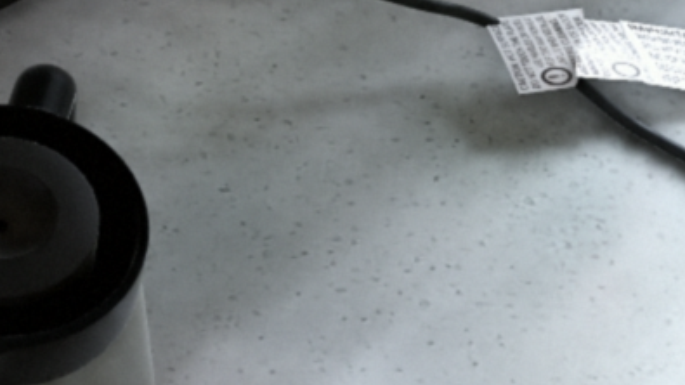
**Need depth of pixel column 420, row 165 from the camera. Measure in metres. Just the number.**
2.0

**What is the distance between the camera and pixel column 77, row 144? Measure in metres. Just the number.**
1.8

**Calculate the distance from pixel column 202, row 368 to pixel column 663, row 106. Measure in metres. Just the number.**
0.3

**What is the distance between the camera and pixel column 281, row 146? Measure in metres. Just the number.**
2.0

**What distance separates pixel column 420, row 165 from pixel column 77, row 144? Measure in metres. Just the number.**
0.3

